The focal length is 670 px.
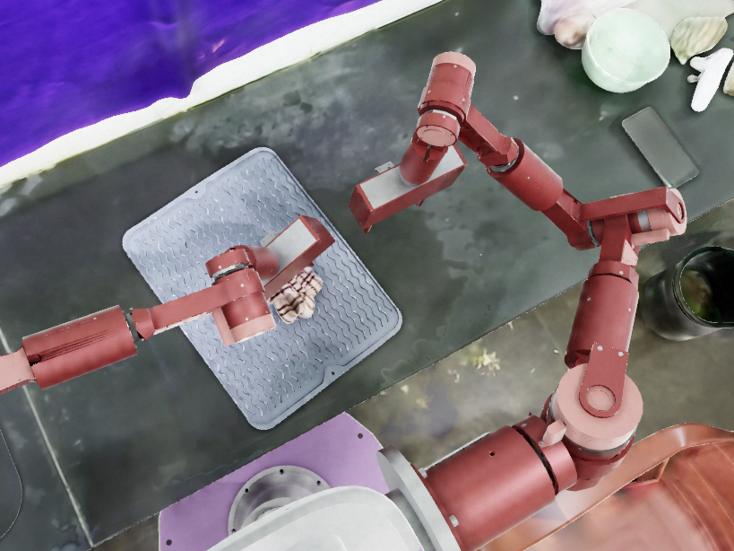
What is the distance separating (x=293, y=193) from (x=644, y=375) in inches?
53.26

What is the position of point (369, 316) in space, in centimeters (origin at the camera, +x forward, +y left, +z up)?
(110.7, -0.4, -6.7)

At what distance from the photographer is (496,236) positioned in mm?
1172

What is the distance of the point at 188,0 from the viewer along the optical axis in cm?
90.1

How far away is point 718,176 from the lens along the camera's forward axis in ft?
4.116

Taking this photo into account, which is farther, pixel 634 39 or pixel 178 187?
pixel 634 39

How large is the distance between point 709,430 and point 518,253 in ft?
1.755

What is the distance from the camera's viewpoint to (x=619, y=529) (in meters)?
1.470

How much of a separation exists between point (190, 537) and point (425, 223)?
879 millimetres

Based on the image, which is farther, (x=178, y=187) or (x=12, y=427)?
(x=178, y=187)

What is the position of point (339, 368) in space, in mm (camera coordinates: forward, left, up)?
(1073, 45, -149)

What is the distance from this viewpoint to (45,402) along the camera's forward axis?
101.2 centimetres

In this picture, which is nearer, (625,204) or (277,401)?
(625,204)

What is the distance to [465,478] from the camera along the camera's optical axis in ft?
2.253

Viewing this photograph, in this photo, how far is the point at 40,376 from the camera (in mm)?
680

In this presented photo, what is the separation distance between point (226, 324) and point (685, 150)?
3.087 feet

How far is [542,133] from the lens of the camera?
4.053ft
